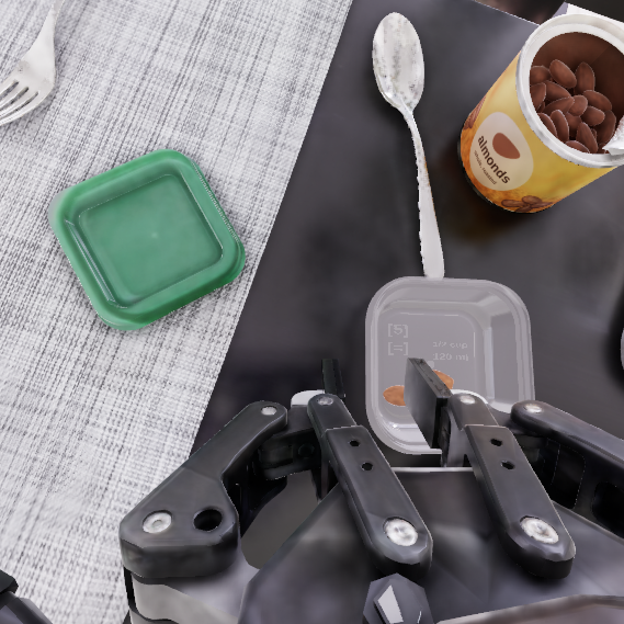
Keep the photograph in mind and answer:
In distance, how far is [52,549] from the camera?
18.5 centimetres

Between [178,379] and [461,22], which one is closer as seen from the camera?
[178,379]

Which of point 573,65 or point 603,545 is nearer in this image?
point 603,545

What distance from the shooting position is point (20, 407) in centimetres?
19.8

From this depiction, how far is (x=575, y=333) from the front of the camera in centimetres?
25.0

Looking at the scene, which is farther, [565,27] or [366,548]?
[565,27]

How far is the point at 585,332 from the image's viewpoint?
251 mm

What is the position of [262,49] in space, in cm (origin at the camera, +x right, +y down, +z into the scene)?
(-3.2, -16.7, 24.9)

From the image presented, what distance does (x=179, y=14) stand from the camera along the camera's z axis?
0.247m

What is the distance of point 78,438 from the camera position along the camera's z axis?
198 mm

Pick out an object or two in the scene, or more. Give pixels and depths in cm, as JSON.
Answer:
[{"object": "green square lid", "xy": [135, 215], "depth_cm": 21.9}, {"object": "silver spoon", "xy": [397, 52], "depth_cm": 25.9}, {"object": "almond", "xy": [583, 77], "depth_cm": 23.2}, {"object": "silver fork", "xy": [41, 76], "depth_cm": 22.6}, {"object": "can", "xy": [519, 155], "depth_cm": 21.4}]

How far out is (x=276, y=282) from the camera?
0.229 metres

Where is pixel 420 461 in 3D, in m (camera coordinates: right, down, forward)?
(0.063, 0.088, 0.223)

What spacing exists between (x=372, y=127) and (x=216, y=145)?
101 mm

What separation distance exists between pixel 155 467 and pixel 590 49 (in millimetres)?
340

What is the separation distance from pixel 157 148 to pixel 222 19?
0.097 meters

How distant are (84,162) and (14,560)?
8.40 inches

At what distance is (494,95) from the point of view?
8.75 inches
